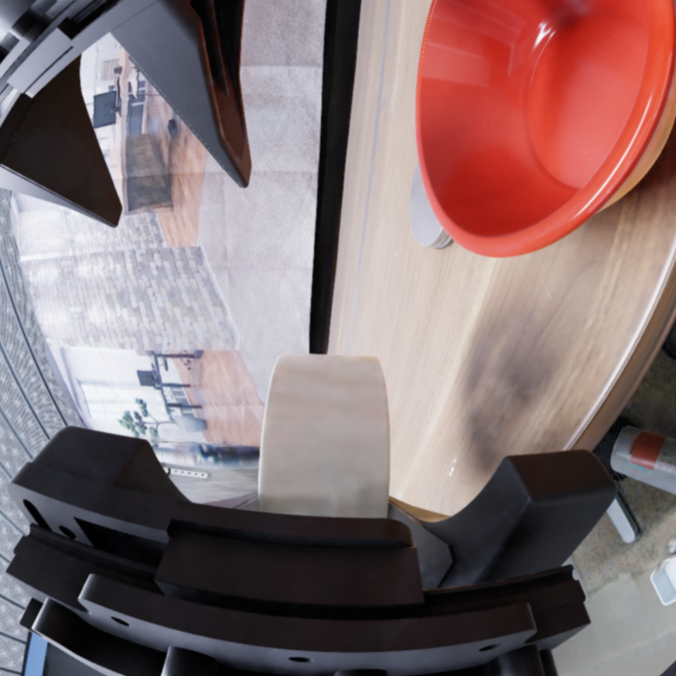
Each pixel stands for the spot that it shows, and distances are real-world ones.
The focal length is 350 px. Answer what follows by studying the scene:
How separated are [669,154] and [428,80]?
13.4cm

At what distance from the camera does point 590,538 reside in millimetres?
838

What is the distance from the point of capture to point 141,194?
0.65 meters

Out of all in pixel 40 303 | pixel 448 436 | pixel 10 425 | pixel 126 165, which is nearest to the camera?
pixel 448 436

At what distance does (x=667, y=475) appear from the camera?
512 mm

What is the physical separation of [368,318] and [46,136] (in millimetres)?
453

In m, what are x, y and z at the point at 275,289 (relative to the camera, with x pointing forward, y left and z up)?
(0.815, 0.146, 0.114)

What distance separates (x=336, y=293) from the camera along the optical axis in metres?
0.83

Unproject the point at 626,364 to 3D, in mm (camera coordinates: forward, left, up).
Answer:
(104, -111, -10)

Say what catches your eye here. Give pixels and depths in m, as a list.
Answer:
- red bowl [546,68]: 0.121 m

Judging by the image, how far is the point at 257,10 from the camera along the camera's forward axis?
466mm

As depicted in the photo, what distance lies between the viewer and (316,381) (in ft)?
0.47

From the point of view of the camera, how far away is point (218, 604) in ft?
0.10

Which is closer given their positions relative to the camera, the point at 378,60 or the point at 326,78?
the point at 378,60

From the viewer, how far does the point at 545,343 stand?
0.15 metres

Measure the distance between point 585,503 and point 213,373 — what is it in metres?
0.98

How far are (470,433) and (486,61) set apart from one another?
229mm

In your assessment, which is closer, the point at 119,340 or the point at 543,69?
the point at 543,69
